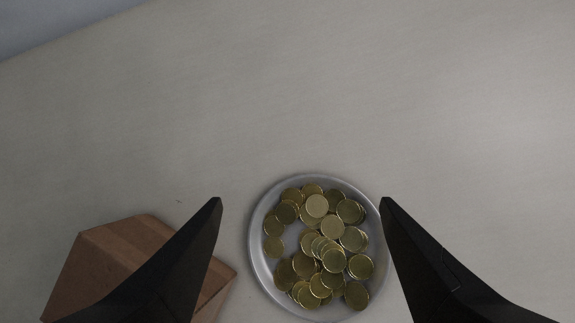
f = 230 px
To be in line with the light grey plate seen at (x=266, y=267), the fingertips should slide 4.8 centimeters left.
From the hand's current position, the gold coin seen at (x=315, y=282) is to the right.
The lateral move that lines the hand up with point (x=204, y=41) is 16.7 centimeters left.
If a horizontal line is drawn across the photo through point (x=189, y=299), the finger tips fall above it.
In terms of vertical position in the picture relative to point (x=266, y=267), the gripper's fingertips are further up.
